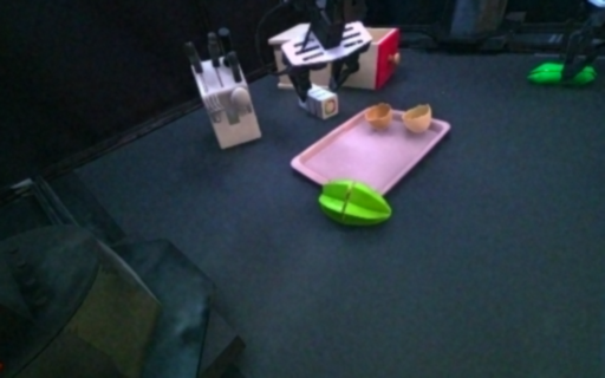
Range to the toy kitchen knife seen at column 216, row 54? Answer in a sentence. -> It's about 39.6 centimeters away.
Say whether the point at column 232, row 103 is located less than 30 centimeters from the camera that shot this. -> no
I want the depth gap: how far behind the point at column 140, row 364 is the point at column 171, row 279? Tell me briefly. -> 5.5 centimeters farther.
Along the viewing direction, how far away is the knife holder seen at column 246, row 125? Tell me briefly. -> About 46.6 centimeters from the camera.
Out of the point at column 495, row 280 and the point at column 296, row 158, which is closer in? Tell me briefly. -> Closer: the point at column 495, row 280
